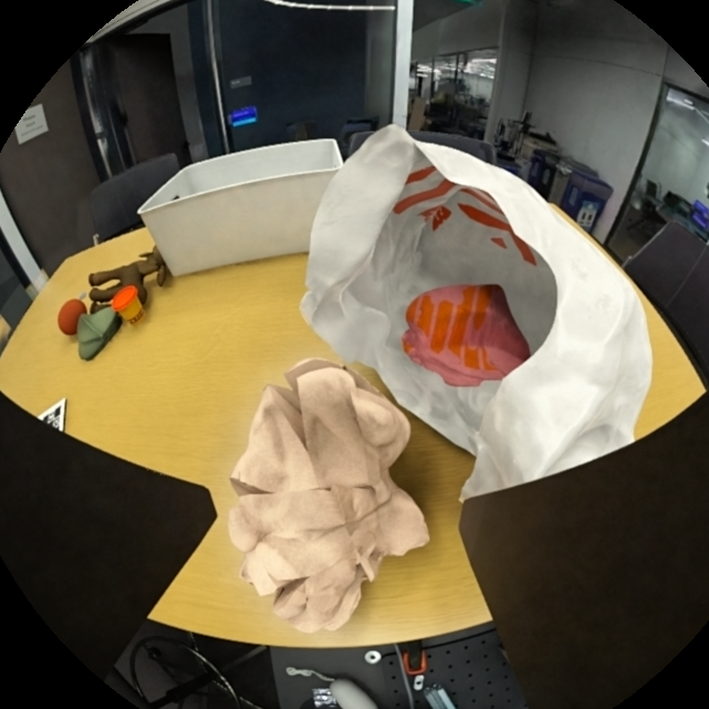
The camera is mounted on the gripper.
Work out how far the red-orange ball at [68, 312] is from the white bin at [293, 179]. Tell me briefly.
Roughly 532 mm.
From where this photo was taken, how far away is the red-orange ball at [68, 312]? Tell me briefly.
Looks like 400 mm.
Check which of the beige-pink cloth at [347, 518] and the white bin at [293, 179] is farther from the camera. Answer in a sentence.
My answer is the white bin.
How far away from the viewer does the spot at [273, 456] sit? Answer in a sentence.
Its depth is about 203 mm.
Quick one: depth of the spot at [126, 385]? Answer in a sentence.
Its depth is about 360 mm.
How much farther from the viewer is the spot at [257, 358] than the spot at [439, 448]? Answer in a sentence.
The gap is 85 mm.
Can you tell how far the spot at [279, 314] is from the camera? Answer in a sentence.
I'd say 430 mm.
For this image, determine the depth of the spot at [339, 433]. Tell me briefly.
Maybe 204 mm.
